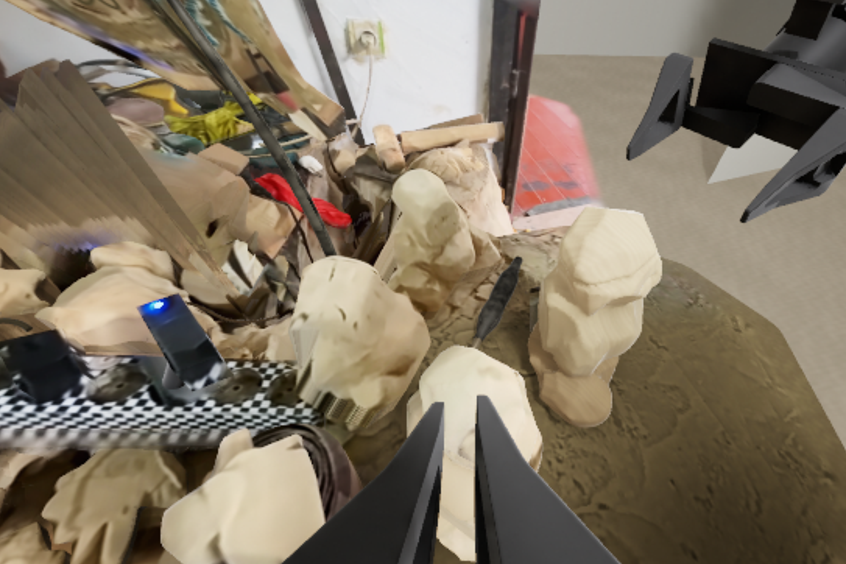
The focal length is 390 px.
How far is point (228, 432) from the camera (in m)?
0.317
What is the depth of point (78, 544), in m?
0.270
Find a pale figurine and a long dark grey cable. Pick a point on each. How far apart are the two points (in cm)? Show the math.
Pale figurine: pixel (597, 270), depth ≈ 25.3 cm
Long dark grey cable: pixel (289, 175), depth ≈ 27.3 cm
Gap across the image ≈ 21.7 cm
Depth gap = 27.3 − 25.3 = 2.0 cm
Total distance = √(gap across the image² + depth gap²) = √(21.7² + 2.0²) = 21.8 cm
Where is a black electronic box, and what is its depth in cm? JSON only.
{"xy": [192, 351], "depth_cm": 28.7}
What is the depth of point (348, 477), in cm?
25.7
